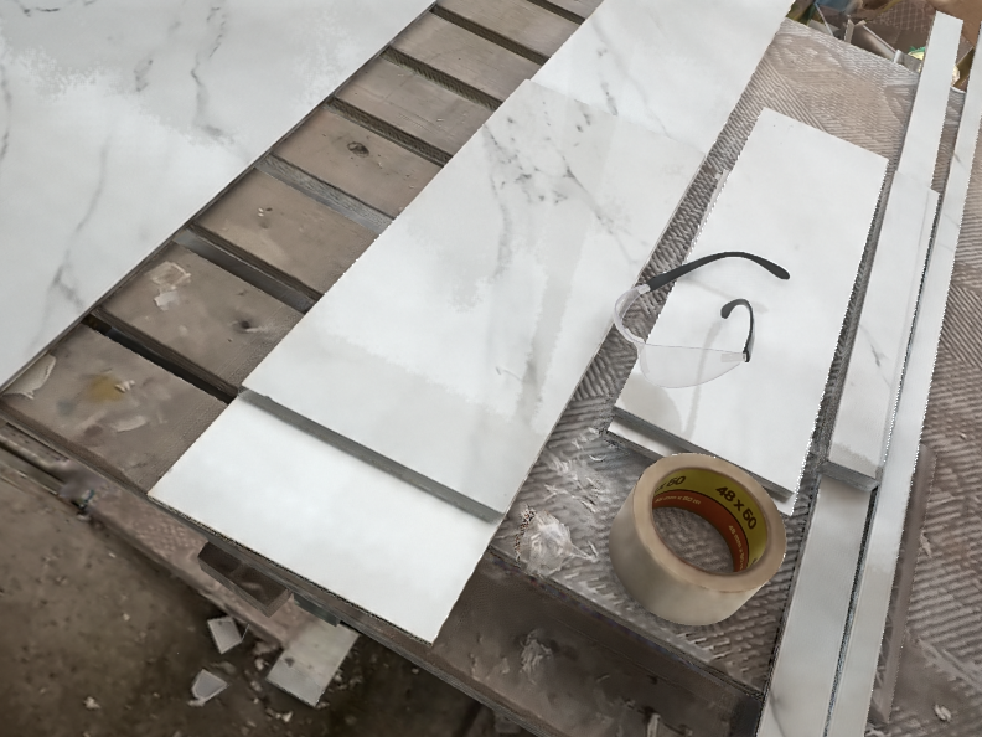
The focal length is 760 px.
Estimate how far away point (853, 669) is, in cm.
49.3
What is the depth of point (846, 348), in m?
0.657
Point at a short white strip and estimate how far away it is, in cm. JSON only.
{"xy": [900, 278], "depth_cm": 70.5}
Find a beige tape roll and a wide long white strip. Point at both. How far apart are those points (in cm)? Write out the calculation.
Beige tape roll: at (668, 592), depth ~ 47.5 cm
Wide long white strip: at (795, 732), depth ~ 46.5 cm
Difference in the image plane ~ 11.2 cm
Depth difference = 47.5 - 46.5 = 1.0 cm
Total distance = sqrt(difference in the image plane**2 + depth difference**2) = sqrt(11.2**2 + 1.0**2) = 11.2 cm
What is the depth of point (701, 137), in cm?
79.2
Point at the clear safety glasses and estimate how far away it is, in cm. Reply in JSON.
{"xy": [655, 359], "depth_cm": 54.6}
